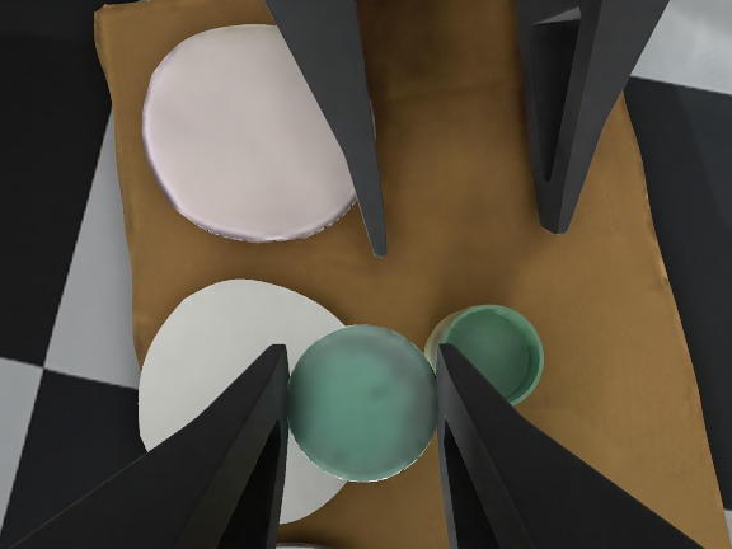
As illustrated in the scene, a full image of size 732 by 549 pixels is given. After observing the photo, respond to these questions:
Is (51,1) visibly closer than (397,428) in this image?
No

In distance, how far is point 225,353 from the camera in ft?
0.60

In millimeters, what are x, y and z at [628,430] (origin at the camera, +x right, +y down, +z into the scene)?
(84, 50, 187)

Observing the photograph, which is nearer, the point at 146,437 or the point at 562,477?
the point at 562,477

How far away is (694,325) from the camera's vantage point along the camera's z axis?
0.641 feet

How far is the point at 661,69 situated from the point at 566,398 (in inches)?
4.69

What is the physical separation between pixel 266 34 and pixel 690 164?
0.15 meters

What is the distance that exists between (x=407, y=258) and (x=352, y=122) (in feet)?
0.20

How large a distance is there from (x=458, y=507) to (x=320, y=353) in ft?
0.13

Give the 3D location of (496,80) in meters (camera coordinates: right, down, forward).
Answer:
(0.044, -0.066, 0.199)

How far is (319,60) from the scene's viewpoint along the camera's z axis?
0.433 feet

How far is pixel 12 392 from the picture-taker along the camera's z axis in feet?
0.63

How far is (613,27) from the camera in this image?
0.13 meters

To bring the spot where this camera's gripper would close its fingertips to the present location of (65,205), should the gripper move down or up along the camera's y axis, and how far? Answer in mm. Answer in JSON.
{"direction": "up", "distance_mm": 42}

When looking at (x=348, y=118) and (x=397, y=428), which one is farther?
(x=348, y=118)

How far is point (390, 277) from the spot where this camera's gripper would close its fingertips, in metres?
0.07

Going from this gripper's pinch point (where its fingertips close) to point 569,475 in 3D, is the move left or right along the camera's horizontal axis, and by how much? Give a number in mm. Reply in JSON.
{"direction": "right", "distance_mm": 24}

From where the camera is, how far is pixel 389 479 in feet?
0.60

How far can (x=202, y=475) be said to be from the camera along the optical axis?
0.07 m

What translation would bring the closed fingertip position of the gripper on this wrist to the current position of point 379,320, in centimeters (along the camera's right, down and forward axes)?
(0.5, -0.4, 7.1)

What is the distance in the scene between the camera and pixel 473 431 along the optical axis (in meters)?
0.08

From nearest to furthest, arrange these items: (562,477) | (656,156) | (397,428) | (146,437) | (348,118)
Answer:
(562,477) → (397,428) → (348,118) → (146,437) → (656,156)

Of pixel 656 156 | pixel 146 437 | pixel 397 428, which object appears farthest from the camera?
pixel 656 156

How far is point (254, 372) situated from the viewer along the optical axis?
9.8 cm

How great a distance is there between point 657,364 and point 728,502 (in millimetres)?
50

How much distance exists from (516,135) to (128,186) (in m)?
0.13

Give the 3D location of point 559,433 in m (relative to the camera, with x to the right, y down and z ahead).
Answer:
(0.062, 0.051, 0.186)
